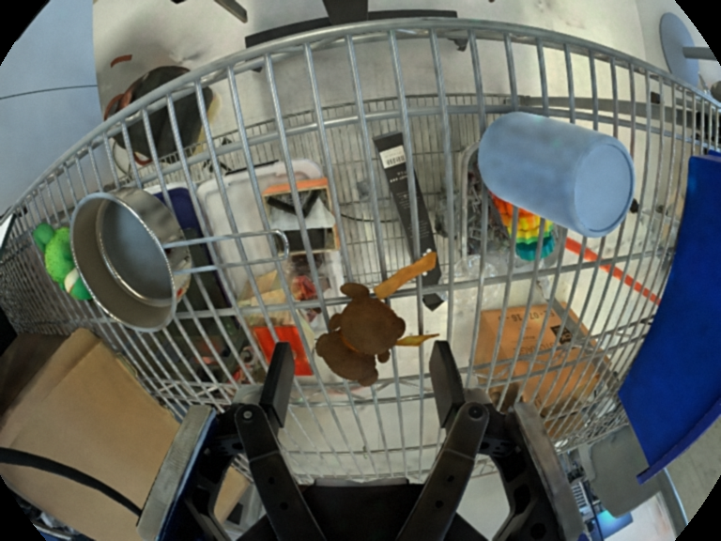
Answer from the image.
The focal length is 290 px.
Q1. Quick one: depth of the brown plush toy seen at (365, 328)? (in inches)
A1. Depth: 6.0 in.

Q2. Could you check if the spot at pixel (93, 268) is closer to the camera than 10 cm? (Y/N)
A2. N

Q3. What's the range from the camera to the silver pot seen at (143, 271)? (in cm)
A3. Looks like 16.2 cm.

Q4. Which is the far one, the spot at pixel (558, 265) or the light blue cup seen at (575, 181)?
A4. The spot at pixel (558, 265) is farther.

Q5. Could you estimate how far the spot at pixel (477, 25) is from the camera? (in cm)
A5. 9.0 cm from the camera.

